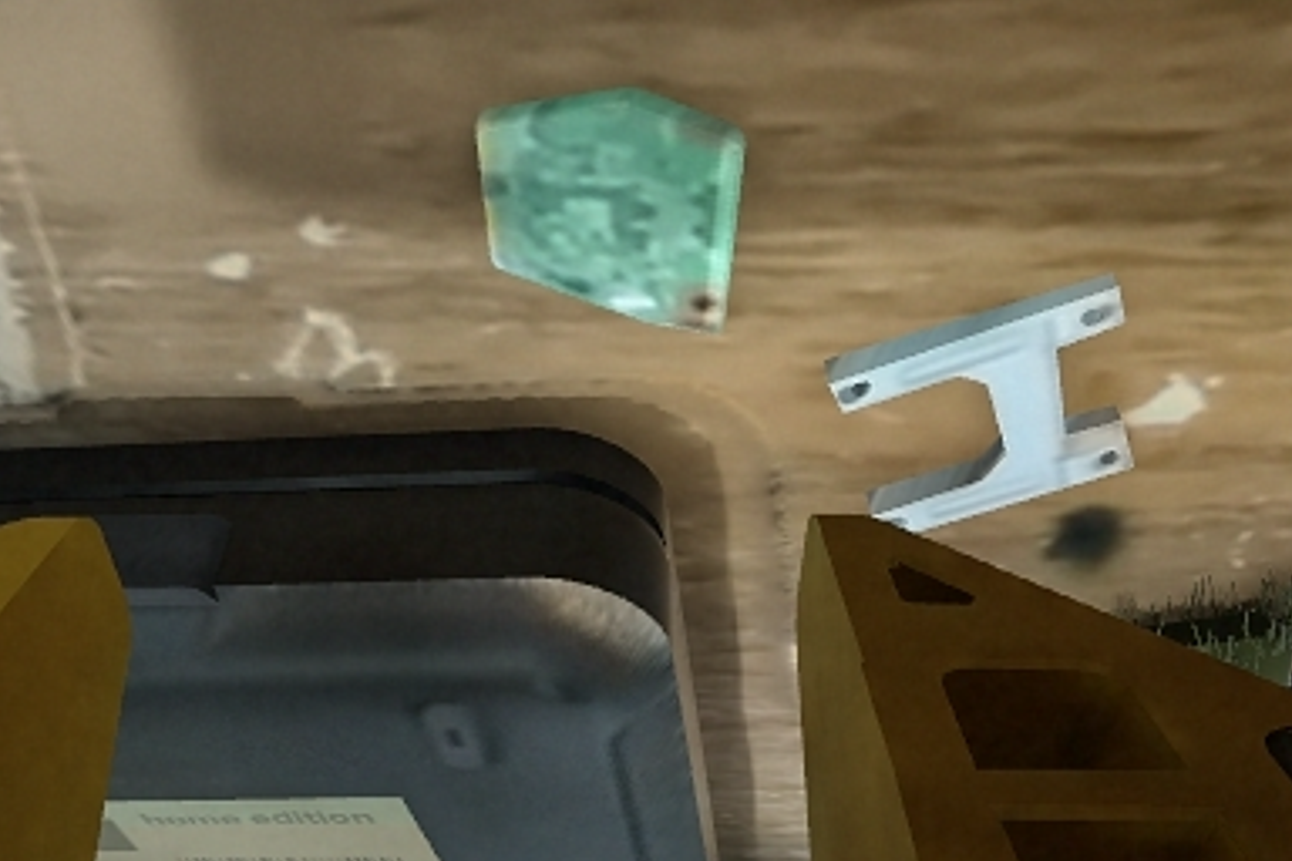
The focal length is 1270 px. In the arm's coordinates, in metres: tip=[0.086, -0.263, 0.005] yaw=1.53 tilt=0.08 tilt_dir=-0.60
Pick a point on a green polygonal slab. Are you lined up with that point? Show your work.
Green polygonal slab: at (583, 193)
Where the gripper would land: (509, 192)
Error right in the picture ≈ 0.007 m
Error up in the picture ≈ 0.000 m
Picture right, in the arm's axes = (cos(yaw), sin(yaw)) = (cos(1.53), sin(1.53)) = (0.041, 0.999)
Picture up, in the arm's axes = (-sin(yaw), cos(yaw)) = (-0.999, 0.041)
Move = error right × picture right + error up × picture up = 0.007 × (0.041, 0.999) + 0.000 × (-0.999, 0.041) = (0.000, 0.007) m
New position = tip + move = (0.086, -0.263) + (0.000, 0.007) = (0.086, -0.256) m
Length of the move = √(0.000² + 0.007²) = 0.007 m
Lined up (within 0.02 m)? 0.007 < 0.02, so yes
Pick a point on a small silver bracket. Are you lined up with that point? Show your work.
Small silver bracket: at (1031, 459)
Where the gripper would land: (509, 192)
Error right in the picture ≈ 0.061 m
Error up in the picture ≈ -0.039 m
Picture right, in the arm's axes = (cos(yaw), sin(yaw)) = (cos(1.53), sin(1.53)) = (0.041, 0.999)
Picture up, in the arm's axes = (-sin(yaw), cos(yaw)) = (-0.999, 0.041)
Move = error right × picture right + error up × picture up = 0.061 × (0.041, 0.999) + (-0.039) × (-0.999, 0.041) = (0.041, 0.059) m
New position = tip + move = (0.086, -0.263) + (0.041, 0.059) = (0.127, -0.204) m
Length of the move = √(0.041² + 0.059²) = 0.072 m
Lined up (within 0.02 m)? 0.072 ≥ 0.02, so no
